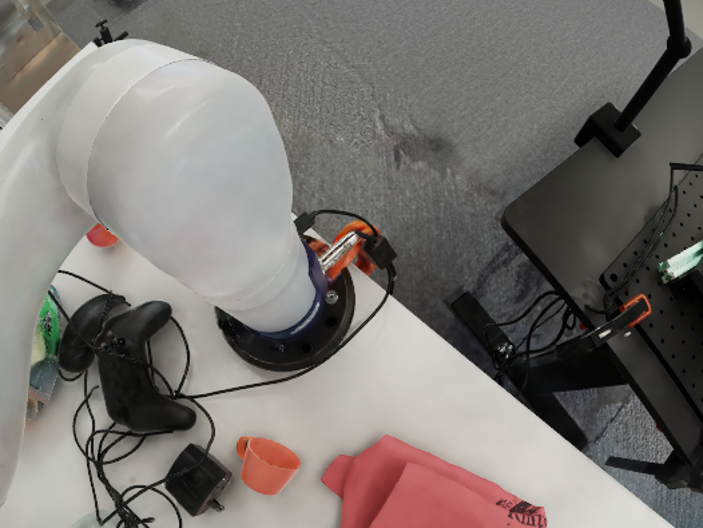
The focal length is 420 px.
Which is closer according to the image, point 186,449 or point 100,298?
point 186,449

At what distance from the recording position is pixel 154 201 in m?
0.139

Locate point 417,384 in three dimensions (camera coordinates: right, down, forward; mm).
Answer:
(70, 129, 429)

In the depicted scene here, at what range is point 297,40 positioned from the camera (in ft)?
5.301

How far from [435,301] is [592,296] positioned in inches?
30.75

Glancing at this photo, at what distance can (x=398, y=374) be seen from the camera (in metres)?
0.434

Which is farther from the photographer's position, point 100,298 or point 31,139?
point 100,298

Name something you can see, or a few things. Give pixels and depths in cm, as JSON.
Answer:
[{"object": "orange cup", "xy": [257, 471], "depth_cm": 36.1}, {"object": "black game controller", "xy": [120, 377], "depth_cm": 40.8}, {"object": "travel adapter", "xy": [187, 487], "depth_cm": 35.8}]

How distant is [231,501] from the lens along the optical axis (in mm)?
399

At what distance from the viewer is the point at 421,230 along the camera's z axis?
4.198 ft

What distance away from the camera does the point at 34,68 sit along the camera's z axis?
3.350ft

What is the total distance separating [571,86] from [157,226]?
1.784 metres

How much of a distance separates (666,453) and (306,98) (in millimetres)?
1795

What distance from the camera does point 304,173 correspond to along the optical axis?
1380mm

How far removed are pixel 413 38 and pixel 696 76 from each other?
1264 millimetres

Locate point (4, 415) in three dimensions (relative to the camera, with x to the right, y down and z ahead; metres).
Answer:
(-0.159, 0.068, 0.135)

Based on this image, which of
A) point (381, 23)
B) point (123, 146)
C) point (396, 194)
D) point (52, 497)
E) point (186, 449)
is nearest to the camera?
point (123, 146)

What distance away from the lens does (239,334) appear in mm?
426
